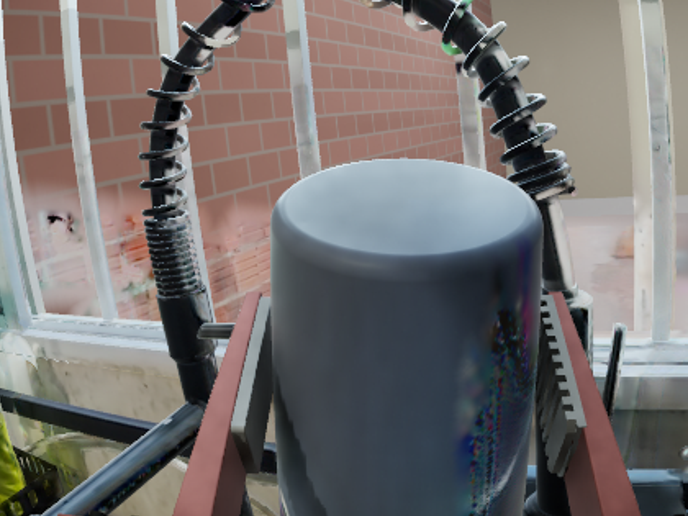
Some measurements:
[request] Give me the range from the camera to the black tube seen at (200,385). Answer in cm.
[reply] 34.4cm.
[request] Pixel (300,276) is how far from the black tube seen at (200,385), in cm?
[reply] 25.2cm.
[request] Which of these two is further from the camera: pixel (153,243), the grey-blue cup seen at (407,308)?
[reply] Pixel (153,243).
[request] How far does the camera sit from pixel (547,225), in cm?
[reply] 23.6cm.
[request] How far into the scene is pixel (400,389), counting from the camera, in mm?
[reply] 114mm.
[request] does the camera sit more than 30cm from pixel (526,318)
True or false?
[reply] False.
